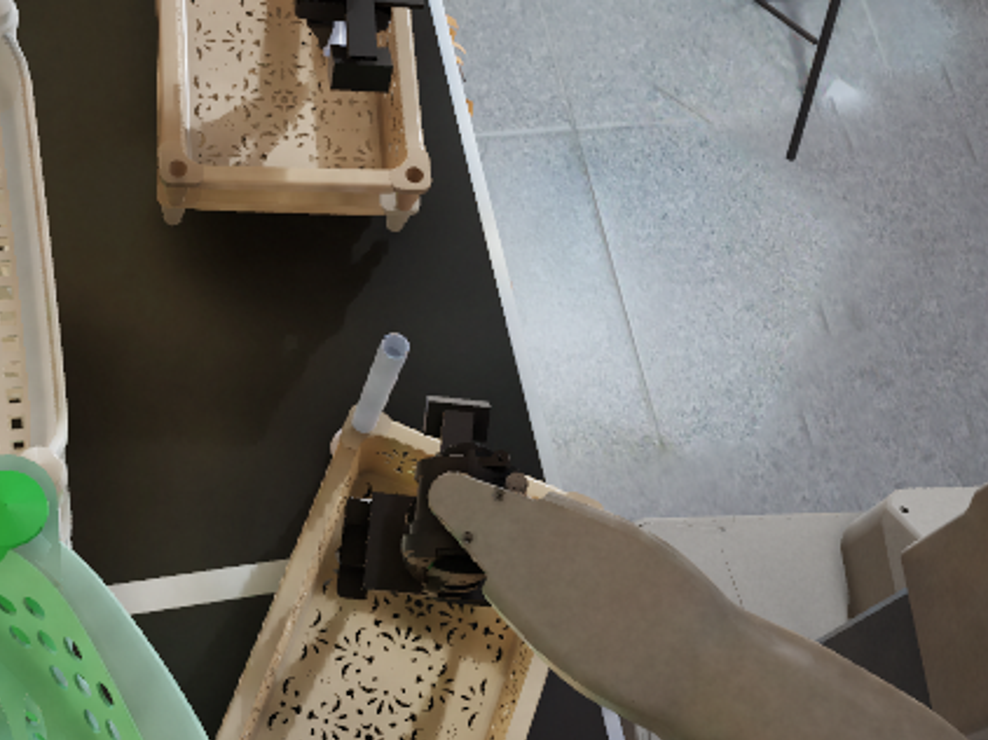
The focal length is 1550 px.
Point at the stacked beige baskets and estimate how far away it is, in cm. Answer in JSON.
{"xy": [293, 172], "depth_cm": 113.9}
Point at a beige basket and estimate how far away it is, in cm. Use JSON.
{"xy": [399, 673], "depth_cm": 110.8}
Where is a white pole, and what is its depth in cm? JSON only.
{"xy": [394, 343], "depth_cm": 101.0}
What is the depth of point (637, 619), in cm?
83.6
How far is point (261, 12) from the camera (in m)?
1.245
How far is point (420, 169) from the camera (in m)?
1.163
